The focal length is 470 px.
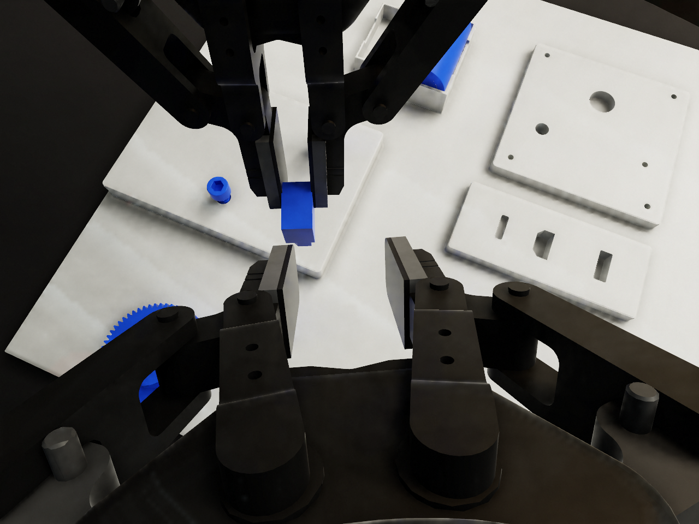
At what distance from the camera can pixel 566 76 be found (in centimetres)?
33.0

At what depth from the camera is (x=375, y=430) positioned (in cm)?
7.6

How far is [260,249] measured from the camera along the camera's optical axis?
282 mm

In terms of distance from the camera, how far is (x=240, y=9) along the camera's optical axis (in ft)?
0.42

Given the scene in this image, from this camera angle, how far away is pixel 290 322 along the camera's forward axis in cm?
13.8

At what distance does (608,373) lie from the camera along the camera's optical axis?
0.288ft

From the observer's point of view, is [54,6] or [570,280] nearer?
[54,6]

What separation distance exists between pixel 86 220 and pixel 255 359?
10.90 inches

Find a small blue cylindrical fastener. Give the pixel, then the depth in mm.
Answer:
(217, 183), 283 mm

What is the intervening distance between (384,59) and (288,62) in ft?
0.65

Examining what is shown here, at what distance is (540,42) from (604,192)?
130 millimetres

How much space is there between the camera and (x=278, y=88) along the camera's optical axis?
0.34 meters

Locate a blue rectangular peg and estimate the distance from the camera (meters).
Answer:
[293, 192], 0.192 meters

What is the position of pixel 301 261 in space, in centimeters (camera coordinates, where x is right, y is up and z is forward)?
(-2.8, 0.0, 28.0)

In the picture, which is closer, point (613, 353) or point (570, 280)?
point (613, 353)

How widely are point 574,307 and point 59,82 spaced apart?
1.251 feet

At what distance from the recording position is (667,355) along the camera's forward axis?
3.47 inches

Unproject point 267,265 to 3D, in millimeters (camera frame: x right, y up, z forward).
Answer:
(-25, -1, 141)

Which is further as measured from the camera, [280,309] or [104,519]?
[280,309]
